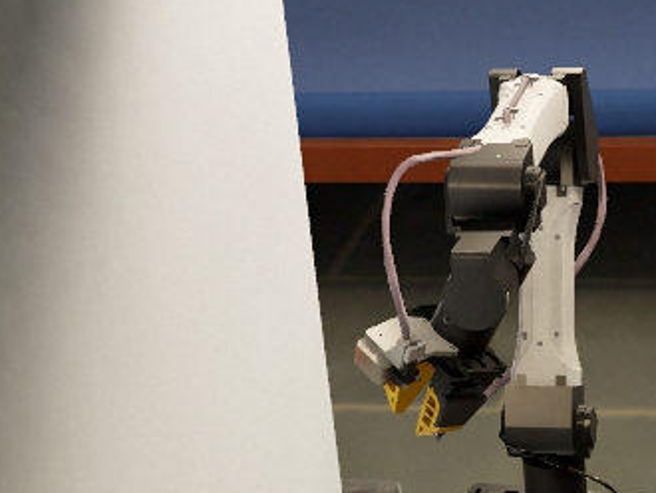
Length of the straight line joining the spot at <297, 311> and the spot at <169, 197> in centimetres? Digits only.
29

Which is closer: the spot at <551, 291>, the spot at <279, 162>?
spot at <279, 162>

Which sits closer to the camera, the spot at <92, 305> or the spot at <259, 229>, in this frame?
spot at <92, 305>

i need the depth for the spot at <164, 336>
In centimetres, please. Digits only.
183

How far away from the viewer does the spot at <169, 197> sit in centimetres? Digits only.
184

Work out how far the spot at <297, 311> is from the camera's viewpoint. In centimetres, please. Digits only.
211

Please estimate how far the spot at <164, 336> lies from the spot at <279, 162>. In centimetres, please. Digits only.
27

